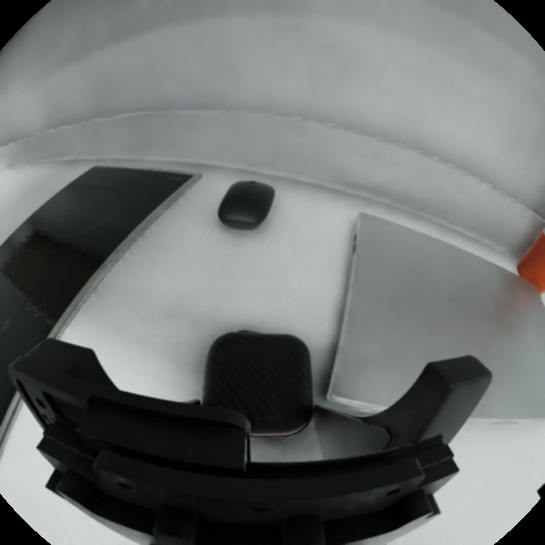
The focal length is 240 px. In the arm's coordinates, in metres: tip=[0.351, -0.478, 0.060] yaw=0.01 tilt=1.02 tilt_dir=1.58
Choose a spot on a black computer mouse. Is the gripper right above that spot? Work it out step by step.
Black computer mouse: at (251, 211)
Going straight down, the gripper lands at: (257, 411)
Gap right in the picture: about -0.016 m
Gap up in the picture: about 0.197 m
Picture right, in the arm's axes = (cos(yaw), sin(yaw)) = (cos(0.01), sin(0.01)) = (1.000, 0.010)
Picture up, in the arm's axes = (-sin(yaw), cos(yaw)) = (-0.010, 1.000)
Move = gap right * picture right + gap up * picture up = -0.016 * (1.000, 0.010) + 0.197 * (-0.010, 1.000) = (-0.018, 0.197) m
Goal = tip + move = (0.351, -0.478) + (-0.018, 0.197) = (0.333, -0.281) m
Length of the move = sqrt((-0.018)^2 + 0.197^2) = 0.198 m
Lined up (within 0.02 m)? 0.198 >= 0.02, so no
